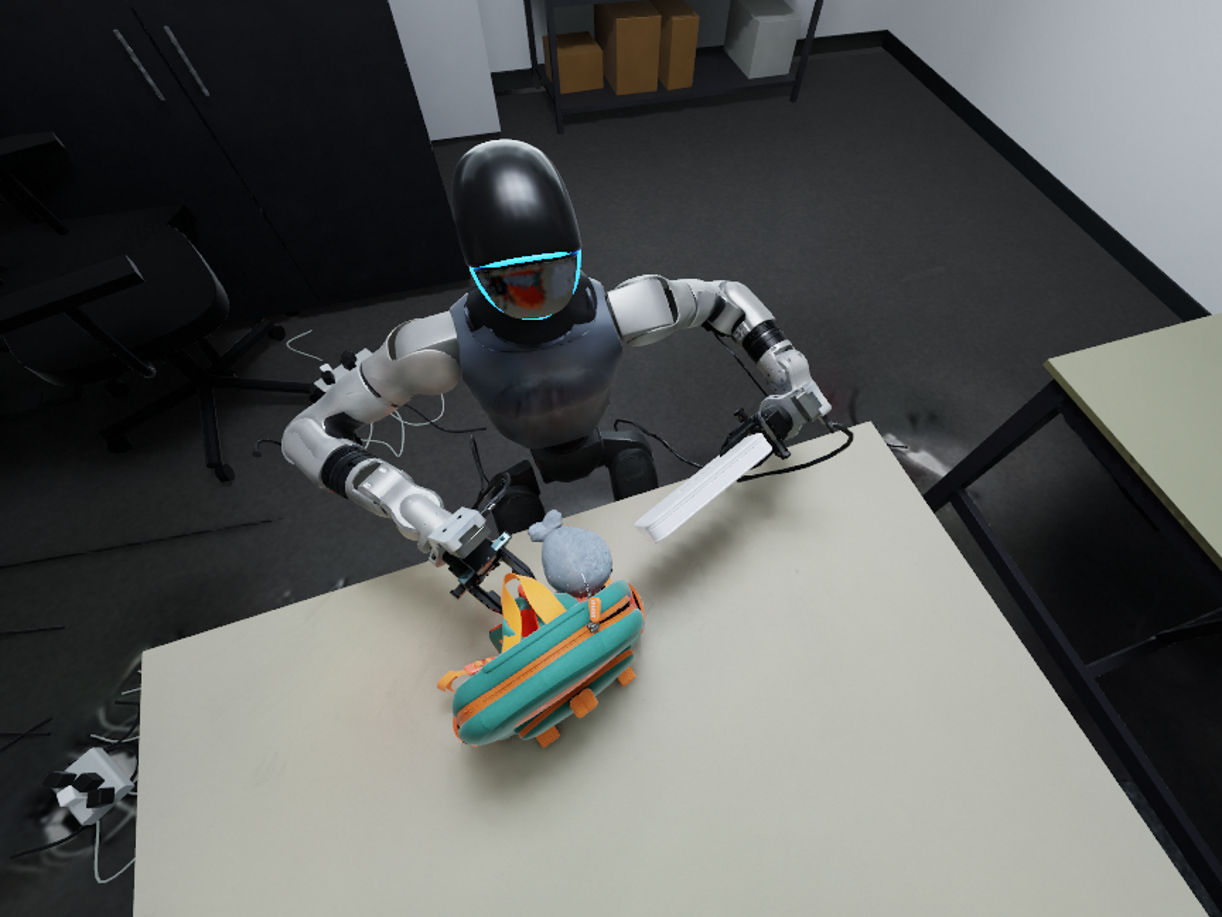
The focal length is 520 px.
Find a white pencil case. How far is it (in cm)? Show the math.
Pixel: (662, 527)
Endpoints: (642, 536), (764, 438)
Apparent size = √((764 − 642)² + (536 − 438)²) = 156 px
Actual size ≈ 20.1 cm
Depth = focal length × actual size ÷ apparent size = 520 × 20.1 ÷ 156 = 67.0 cm
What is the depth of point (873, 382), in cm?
205.0
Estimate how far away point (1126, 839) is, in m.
0.691
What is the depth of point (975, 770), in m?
0.716
